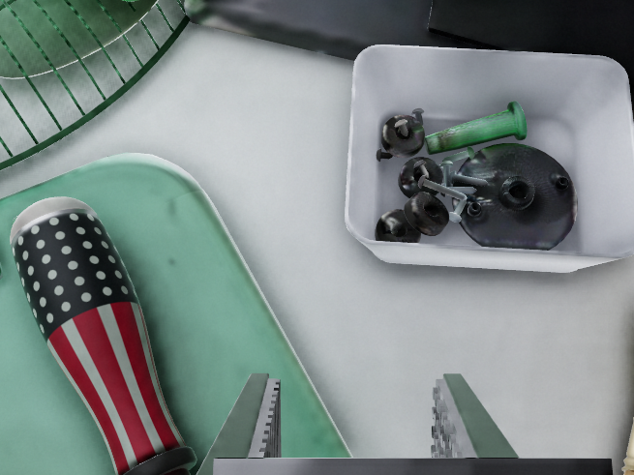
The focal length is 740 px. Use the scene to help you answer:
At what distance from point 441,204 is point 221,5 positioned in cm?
13.7

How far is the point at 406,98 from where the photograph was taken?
0.319 metres

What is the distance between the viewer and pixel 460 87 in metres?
0.312

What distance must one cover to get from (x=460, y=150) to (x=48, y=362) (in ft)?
0.605

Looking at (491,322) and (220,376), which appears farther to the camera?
(491,322)

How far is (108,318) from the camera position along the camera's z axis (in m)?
0.235

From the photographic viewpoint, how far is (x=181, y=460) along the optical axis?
0.223 m

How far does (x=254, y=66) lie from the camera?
0.342m

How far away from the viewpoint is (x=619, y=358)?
0.285 meters

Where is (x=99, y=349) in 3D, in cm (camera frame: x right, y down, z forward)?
(-6.7, 3.5, 23.1)

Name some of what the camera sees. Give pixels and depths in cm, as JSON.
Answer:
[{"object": "green wire fan guard", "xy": [13, 159], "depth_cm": 31.8}, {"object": "red white blue patterned screwdriver", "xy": [72, 266], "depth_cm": 23.9}]

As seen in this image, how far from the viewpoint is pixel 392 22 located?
334 mm

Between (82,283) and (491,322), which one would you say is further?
(491,322)

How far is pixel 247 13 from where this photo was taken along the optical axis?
0.338 metres

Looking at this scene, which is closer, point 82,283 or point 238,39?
point 82,283

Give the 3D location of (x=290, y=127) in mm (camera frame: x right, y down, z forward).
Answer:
(-11, -49, 329)

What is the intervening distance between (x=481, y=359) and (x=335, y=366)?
2.24 inches

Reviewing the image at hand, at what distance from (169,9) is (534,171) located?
0.609 ft
